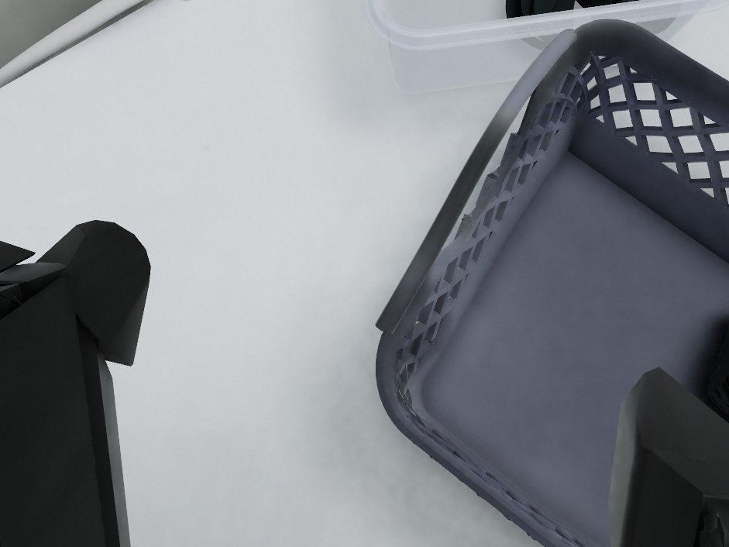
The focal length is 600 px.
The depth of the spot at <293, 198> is 25.8 cm.
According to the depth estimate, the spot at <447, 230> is 16.8 cm from the camera.
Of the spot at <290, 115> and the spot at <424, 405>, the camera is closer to the spot at <424, 405>.
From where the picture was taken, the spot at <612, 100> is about 26.7 cm away.
